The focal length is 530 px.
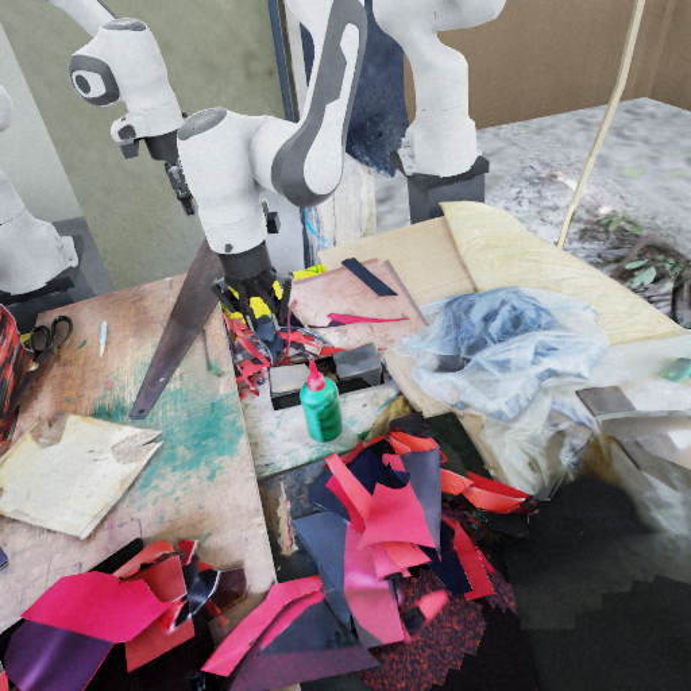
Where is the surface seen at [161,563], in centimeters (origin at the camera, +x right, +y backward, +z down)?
(-17.9, -51.4, 21.2)

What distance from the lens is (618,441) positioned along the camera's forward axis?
650mm

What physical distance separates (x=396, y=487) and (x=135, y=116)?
79.5 centimetres

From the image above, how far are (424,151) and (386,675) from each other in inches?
39.91

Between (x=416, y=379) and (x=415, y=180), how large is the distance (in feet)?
1.974

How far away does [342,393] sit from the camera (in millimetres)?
831

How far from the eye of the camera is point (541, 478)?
0.646 m

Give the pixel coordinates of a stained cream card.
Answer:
(56,460)

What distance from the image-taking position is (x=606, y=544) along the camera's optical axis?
1.817ft

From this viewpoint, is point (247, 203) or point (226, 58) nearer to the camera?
point (247, 203)

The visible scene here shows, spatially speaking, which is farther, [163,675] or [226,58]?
[226,58]

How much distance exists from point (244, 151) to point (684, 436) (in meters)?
0.686

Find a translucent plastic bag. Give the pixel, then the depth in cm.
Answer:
(548, 424), 69.8 cm

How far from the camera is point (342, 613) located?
562 mm

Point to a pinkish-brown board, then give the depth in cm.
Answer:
[355,298], 97.5 cm

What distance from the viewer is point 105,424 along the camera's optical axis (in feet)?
2.542

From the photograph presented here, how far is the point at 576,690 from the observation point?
19.23 inches

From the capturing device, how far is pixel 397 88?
1.400m

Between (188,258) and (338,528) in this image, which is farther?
(188,258)

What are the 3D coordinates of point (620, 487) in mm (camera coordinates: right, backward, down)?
(318, -613, 165)
